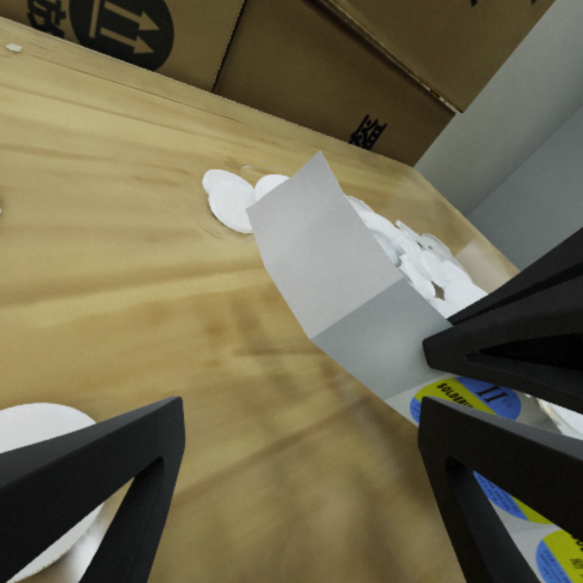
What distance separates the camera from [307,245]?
149 millimetres

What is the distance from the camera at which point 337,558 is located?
0.156 m

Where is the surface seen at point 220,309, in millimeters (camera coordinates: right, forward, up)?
(-46, 219, -11)

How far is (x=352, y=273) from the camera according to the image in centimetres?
13.9

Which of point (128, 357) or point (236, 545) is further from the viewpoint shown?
point (128, 357)

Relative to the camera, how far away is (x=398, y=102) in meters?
0.730

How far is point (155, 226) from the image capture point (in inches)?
9.41

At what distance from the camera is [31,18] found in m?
0.349

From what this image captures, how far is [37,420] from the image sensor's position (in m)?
0.127

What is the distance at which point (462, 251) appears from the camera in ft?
1.886

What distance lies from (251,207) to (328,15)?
51.7 cm

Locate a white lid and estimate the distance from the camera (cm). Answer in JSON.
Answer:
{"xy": [421, 280], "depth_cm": 33.6}

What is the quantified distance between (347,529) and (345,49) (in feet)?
2.198

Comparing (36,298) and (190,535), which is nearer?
(190,535)

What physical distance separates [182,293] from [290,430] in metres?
0.104

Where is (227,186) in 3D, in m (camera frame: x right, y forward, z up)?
(-0.056, 0.299, 0.093)

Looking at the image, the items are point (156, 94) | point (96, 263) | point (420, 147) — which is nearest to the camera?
point (96, 263)

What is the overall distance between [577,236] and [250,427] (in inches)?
6.38
